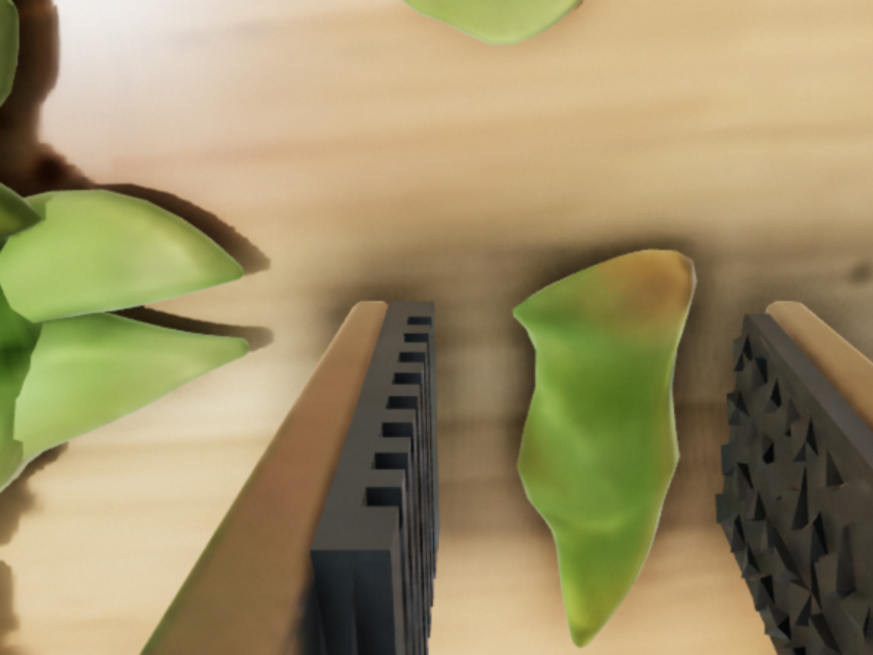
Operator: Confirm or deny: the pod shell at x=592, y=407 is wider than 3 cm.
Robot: no
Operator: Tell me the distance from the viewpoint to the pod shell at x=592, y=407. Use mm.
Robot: 85 mm
